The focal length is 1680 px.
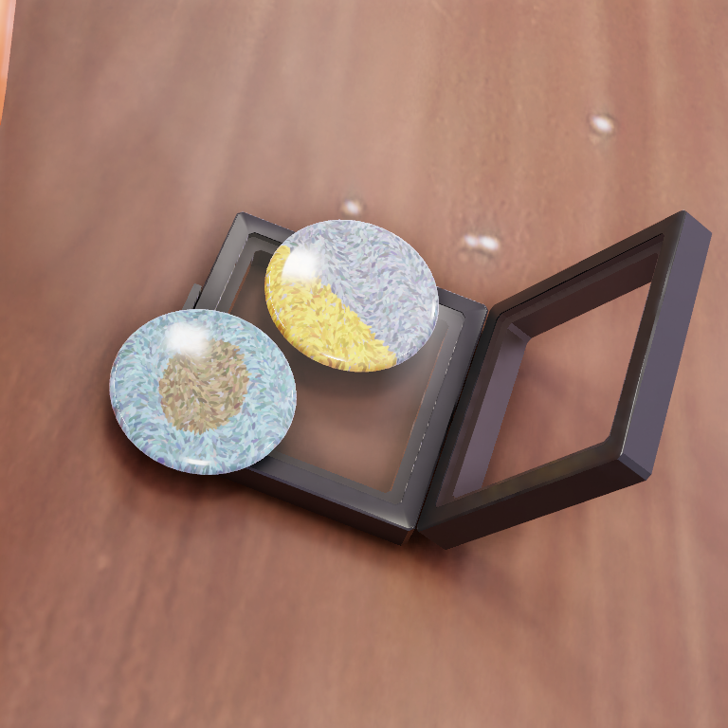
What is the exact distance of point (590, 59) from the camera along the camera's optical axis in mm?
491

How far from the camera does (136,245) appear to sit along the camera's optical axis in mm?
427

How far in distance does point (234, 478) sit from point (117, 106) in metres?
0.11

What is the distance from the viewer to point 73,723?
36.1cm

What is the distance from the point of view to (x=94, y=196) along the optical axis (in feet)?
1.42

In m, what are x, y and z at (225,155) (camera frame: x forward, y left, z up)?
(0.446, 0.037, 0.055)

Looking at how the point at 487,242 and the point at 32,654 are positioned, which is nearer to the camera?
the point at 32,654

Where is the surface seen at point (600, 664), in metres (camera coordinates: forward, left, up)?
(0.394, -0.055, -0.070)

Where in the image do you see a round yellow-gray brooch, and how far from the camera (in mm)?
[367,324], 411 mm

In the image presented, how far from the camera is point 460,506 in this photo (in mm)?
379

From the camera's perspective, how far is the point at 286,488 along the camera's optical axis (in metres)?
0.39

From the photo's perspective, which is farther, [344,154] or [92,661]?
[344,154]

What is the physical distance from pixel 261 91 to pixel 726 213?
13.4 cm

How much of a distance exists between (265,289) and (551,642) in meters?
0.11

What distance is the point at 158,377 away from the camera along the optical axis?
39.2 cm

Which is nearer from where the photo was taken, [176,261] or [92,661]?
[92,661]

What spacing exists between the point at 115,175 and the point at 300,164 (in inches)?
1.95

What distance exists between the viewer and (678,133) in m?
0.48
